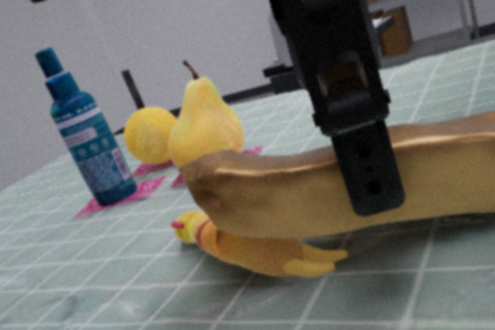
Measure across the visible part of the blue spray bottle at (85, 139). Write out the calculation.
True size: about 4.4 cm
Edge pixels: (67, 149), (109, 128)
Size in pixels = sqrt((109 - 67)^2 + (149 - 128)^2) = 47 px
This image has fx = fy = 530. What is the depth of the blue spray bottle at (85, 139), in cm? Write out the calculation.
Distance from the camera = focal length * true size / size in pixels = 530 * 4.4 / 47 = 49.6 cm
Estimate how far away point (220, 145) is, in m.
0.472
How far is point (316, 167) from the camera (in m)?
0.241
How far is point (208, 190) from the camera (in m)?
0.254
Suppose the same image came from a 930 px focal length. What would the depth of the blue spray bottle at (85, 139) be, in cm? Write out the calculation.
Distance from the camera = focal length * true size / size in pixels = 930 * 4.4 / 47 = 87.1 cm
